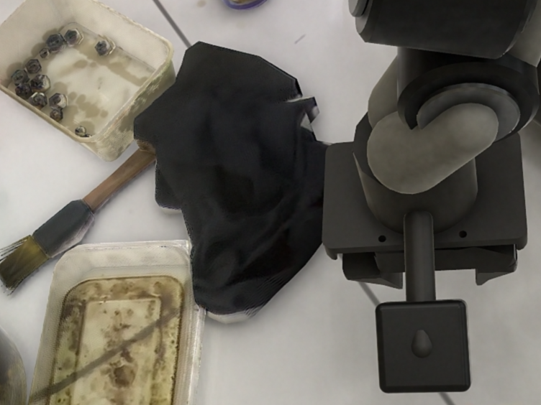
Seen from the camera, the nut @ (55, 47) lies at a depth of eighty-nine centimetres.
The camera sees the paint brush @ (76, 220) at a depth of seventy-nine centimetres.
The camera sees the black rag @ (233, 183) at a depth of seventy-five centimetres.
